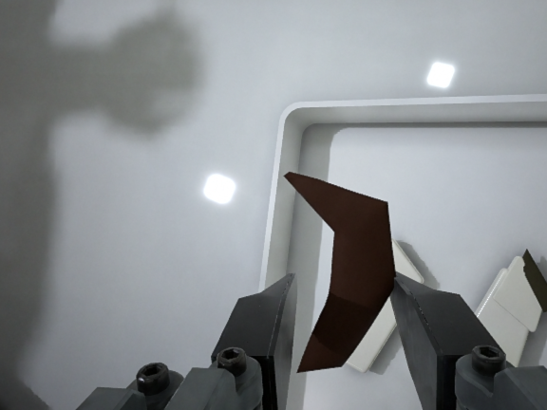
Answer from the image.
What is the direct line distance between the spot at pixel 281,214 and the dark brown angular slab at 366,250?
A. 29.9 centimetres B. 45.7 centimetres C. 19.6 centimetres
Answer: C.
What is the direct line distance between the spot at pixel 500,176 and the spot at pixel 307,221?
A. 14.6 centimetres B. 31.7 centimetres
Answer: A.
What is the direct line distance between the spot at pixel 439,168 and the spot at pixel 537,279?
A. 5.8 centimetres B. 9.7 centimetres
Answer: B.
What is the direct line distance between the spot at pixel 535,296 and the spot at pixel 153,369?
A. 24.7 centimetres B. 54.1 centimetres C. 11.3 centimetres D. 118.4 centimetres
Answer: A.
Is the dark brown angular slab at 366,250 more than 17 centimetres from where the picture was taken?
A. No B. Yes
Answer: A.
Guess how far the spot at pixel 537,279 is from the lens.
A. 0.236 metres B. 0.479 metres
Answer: A.
